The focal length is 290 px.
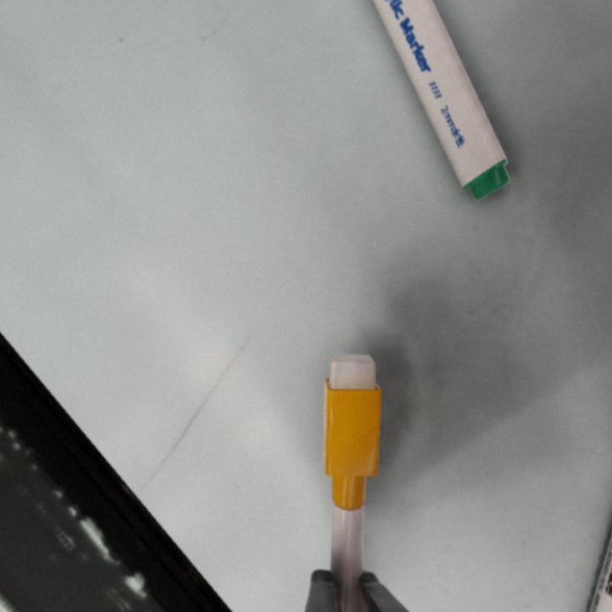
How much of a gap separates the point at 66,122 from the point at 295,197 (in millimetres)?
80

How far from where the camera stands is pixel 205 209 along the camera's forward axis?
104 mm

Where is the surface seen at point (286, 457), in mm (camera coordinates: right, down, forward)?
(-7, 58, 103)

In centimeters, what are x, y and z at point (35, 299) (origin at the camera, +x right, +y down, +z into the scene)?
(-9.7, -0.1, 10.5)

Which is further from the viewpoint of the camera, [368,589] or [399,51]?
[399,51]

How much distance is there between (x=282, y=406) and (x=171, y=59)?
0.121 m

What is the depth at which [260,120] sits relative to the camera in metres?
0.103

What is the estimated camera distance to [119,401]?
10.4cm

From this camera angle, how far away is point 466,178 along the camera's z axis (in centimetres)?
9.7

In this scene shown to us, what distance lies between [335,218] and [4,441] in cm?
14.5

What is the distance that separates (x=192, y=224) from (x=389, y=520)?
5.20 inches

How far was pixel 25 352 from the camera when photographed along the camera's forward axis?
105mm

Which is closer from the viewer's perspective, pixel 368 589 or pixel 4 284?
pixel 368 589

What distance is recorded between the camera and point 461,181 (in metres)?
0.099

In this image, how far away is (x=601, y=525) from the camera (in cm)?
10.1

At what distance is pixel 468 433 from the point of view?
0.102 meters

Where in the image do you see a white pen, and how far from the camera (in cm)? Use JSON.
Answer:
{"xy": [459, 112], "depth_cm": 9.2}
